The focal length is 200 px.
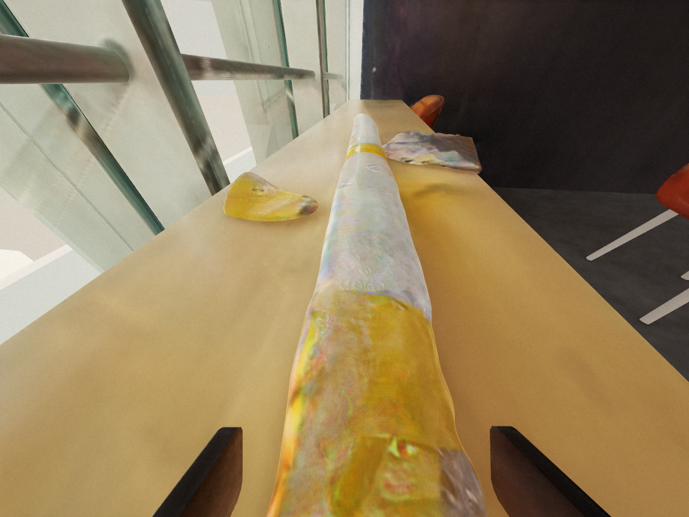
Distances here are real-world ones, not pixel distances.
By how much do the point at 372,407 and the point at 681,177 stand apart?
6.266ft

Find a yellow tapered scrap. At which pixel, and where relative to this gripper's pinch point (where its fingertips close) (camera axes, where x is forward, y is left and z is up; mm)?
(285, 205), offset (187, 84, 132)

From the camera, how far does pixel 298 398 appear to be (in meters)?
0.073

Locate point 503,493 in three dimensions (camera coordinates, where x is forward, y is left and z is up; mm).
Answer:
(60, -47, -70)

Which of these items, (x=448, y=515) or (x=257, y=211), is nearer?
(x=448, y=515)

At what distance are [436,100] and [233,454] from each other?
1876mm

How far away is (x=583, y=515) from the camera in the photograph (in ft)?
0.132

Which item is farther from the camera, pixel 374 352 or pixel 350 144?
pixel 350 144

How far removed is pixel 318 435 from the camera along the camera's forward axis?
0.062 meters

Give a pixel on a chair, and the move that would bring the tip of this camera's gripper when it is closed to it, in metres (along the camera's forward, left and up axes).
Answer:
[675, 200], offset (0.889, -1.578, 0.344)

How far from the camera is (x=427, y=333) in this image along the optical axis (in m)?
0.087

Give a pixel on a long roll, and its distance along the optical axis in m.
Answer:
(374, 315), 0.092 m

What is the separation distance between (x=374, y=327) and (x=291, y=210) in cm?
20.8

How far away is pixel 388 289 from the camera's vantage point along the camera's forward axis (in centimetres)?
10.2

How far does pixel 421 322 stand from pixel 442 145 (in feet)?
1.789

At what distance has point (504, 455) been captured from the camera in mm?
60

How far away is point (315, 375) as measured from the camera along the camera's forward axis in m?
0.076

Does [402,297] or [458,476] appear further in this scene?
[402,297]

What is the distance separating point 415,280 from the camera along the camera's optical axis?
0.109m

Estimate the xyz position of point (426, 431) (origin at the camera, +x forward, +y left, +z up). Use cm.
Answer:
(6.3, -2.6, -5.4)
